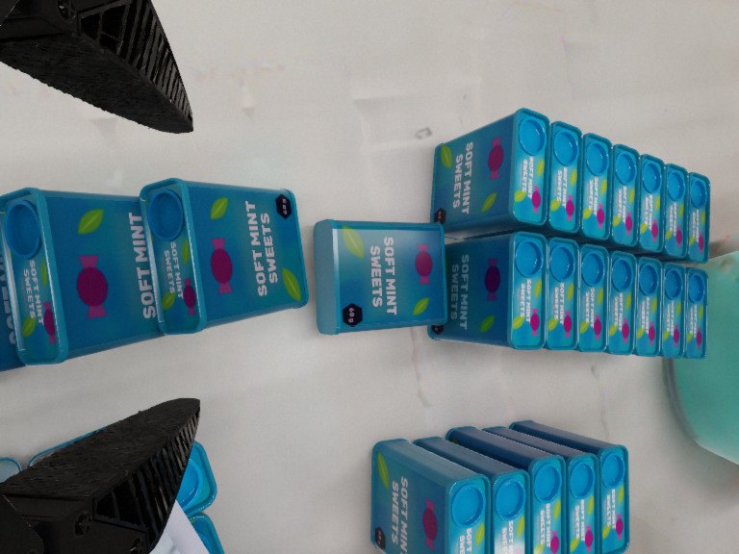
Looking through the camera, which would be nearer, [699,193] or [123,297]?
[123,297]

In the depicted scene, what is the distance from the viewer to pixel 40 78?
13.2cm

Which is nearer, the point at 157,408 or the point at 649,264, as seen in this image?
the point at 157,408

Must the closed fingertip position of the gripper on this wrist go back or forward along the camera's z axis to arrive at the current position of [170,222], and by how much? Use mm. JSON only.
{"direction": "forward", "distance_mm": 82}

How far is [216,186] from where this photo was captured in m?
0.293

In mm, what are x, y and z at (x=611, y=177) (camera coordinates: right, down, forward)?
(197, -81, 415)

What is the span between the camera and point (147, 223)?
0.285 metres

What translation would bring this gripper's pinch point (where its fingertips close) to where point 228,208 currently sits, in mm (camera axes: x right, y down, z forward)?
(-19, -36, 97)

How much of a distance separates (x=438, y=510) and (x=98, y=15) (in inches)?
12.67

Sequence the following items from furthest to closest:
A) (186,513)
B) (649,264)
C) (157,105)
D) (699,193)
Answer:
(699,193) > (649,264) > (186,513) > (157,105)

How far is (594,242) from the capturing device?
1.414 ft

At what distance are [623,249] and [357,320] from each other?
251 millimetres

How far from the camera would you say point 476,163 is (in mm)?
401

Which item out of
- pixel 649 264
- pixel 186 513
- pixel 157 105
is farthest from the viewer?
pixel 649 264

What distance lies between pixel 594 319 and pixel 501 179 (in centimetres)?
13.6

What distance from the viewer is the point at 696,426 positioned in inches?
23.14

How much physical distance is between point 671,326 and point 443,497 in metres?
0.271

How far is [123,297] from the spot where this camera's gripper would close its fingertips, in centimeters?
9.8

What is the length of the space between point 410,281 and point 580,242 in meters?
0.162

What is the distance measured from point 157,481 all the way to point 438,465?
0.255m

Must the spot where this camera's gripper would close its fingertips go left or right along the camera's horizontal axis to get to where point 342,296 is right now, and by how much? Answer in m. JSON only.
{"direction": "right", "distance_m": 0.043}

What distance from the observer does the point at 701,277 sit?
18.74 inches

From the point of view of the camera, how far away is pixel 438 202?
0.440 meters

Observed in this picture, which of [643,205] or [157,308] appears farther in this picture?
[643,205]

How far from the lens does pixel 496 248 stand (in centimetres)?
37.4

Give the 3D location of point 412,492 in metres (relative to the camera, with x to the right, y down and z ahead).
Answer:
(0.030, 0.153, 0.360)

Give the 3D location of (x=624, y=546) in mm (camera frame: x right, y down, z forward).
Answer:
(204, 216, 408)
